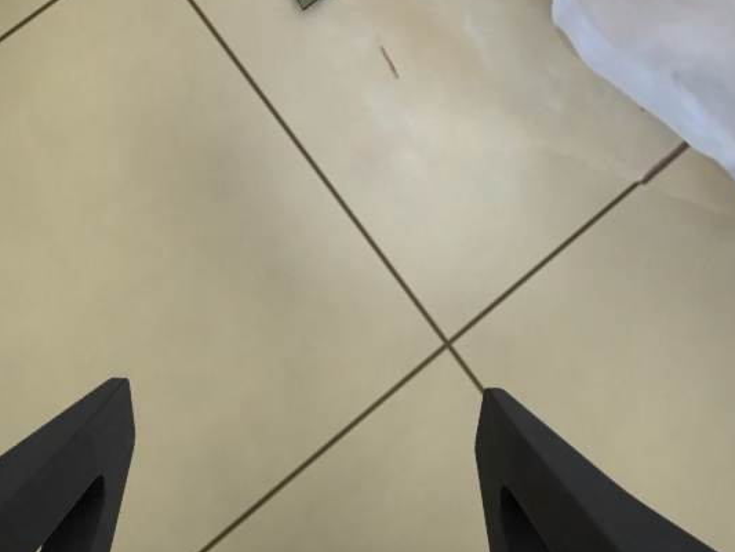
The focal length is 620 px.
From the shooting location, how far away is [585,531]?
7.4 centimetres

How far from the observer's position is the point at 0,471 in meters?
0.07

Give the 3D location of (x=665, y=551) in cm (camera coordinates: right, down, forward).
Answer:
(2.8, 2.5, 6.7)

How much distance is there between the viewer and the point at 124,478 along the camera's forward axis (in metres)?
0.11

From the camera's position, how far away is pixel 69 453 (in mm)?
81

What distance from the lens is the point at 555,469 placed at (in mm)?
82

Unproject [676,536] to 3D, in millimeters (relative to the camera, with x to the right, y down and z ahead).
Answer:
(31, 25, 70)

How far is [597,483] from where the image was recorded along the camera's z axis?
79 millimetres

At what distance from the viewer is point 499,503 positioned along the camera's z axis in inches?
4.00

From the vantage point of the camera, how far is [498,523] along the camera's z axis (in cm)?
10.2

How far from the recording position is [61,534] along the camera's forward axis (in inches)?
3.66

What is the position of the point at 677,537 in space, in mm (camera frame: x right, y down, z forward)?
(31, 25, 70)
